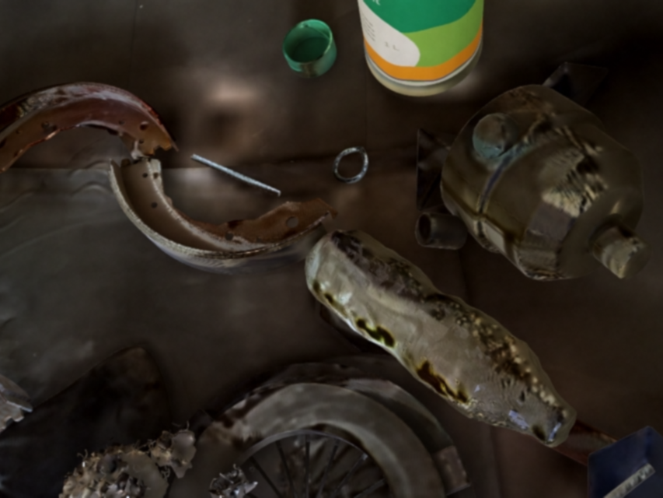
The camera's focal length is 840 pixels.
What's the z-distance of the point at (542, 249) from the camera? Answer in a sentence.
Seen from the camera, the point at (542, 249) lies at a depth of 531 mm.

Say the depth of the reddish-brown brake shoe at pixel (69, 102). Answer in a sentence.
The z-distance from the camera to the reddish-brown brake shoe at pixel (69, 102) is 709 mm.

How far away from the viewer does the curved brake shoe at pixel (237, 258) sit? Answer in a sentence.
The curved brake shoe at pixel (237, 258) lies at roughly 619 mm from the camera.

